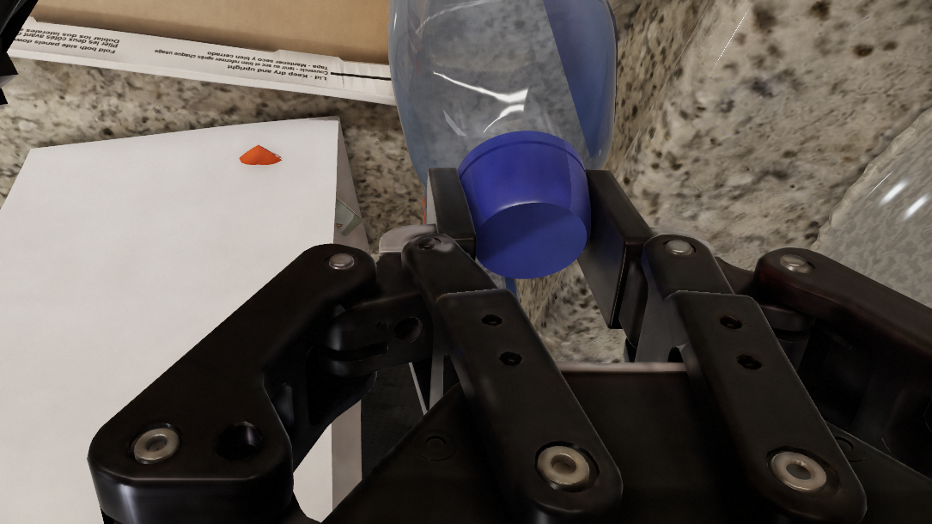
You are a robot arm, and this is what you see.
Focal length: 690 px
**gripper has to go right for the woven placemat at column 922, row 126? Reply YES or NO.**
YES

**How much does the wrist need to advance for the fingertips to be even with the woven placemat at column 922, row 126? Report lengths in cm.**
17.5cm

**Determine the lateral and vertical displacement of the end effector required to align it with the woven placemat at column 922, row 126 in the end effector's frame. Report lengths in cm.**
right by 23.6cm, then down by 4.1cm

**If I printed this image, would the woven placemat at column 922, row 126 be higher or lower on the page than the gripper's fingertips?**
higher

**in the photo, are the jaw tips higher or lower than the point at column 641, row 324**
higher

